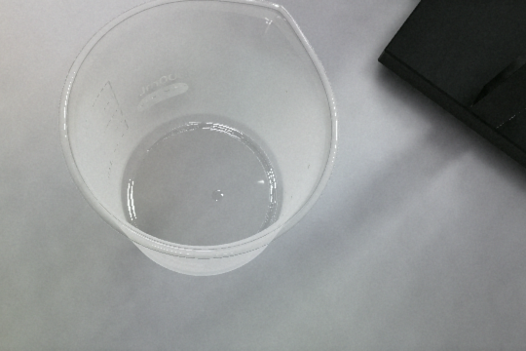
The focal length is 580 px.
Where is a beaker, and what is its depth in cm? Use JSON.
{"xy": [166, 91], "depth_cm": 23.0}
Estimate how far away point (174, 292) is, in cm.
25.4
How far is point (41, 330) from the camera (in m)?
0.24
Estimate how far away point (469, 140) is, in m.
0.29
